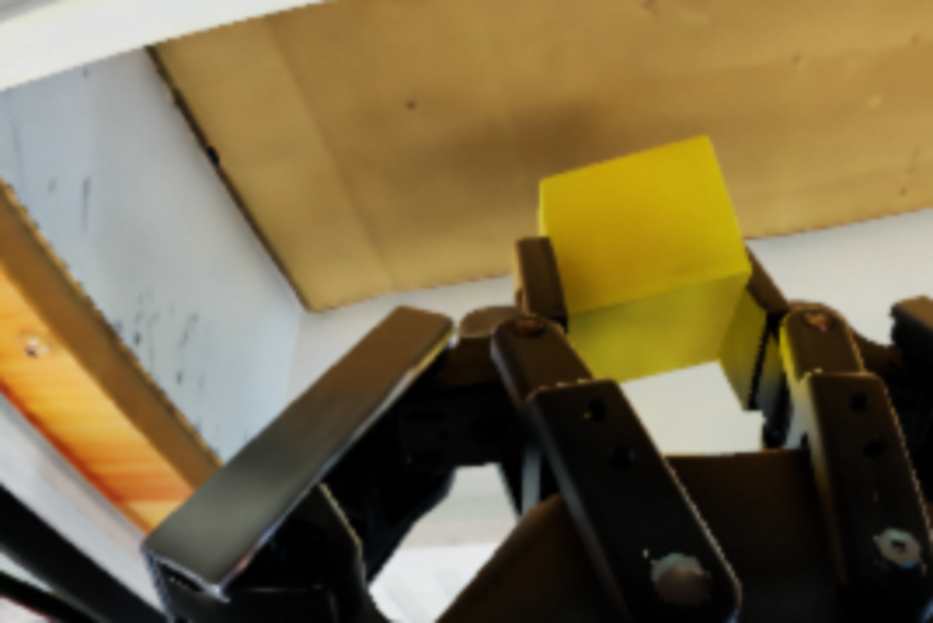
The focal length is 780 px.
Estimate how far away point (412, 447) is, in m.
0.12
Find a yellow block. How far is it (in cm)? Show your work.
Position in the image: (614, 238)
Edge pixels: (620, 157), (677, 368)
Apparent size = √((677 - 620)² + (368 - 157)²) = 219 px
True size ≈ 4.7 cm
Distance from the camera = focal length · true size / apparent size = 780 · 4.7 / 219 = 16.7 cm
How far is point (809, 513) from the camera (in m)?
0.08
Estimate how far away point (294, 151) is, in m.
0.21
